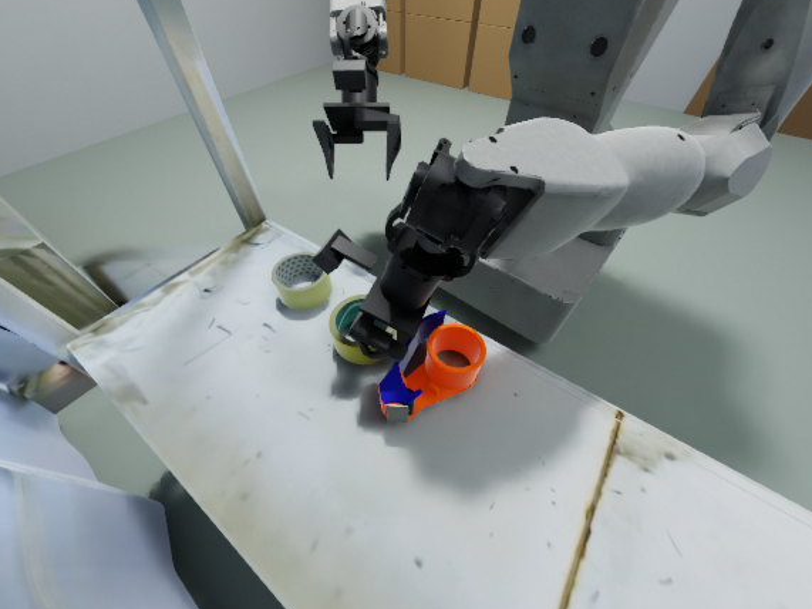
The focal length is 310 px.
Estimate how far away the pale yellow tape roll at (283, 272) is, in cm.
52.0
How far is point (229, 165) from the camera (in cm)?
53.8
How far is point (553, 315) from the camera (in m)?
0.81
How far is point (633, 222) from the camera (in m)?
0.34
